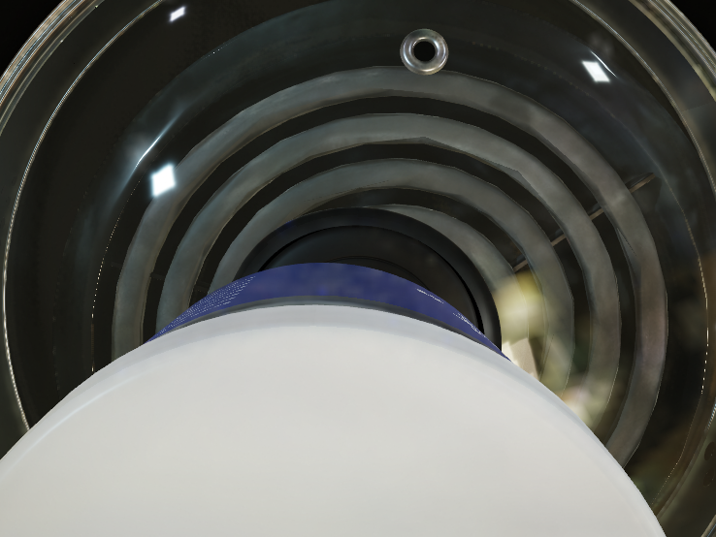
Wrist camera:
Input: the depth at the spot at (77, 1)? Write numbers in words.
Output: Two hundred fifty-one millimetres
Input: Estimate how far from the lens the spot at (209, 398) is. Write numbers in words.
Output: Eighty-two millimetres
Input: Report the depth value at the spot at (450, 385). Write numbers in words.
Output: Eighty-three millimetres
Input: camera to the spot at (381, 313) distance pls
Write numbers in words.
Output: Ninety-two millimetres
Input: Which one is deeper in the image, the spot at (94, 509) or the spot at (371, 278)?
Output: The spot at (371, 278)
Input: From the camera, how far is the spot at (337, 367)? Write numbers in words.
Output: Eighty-two millimetres
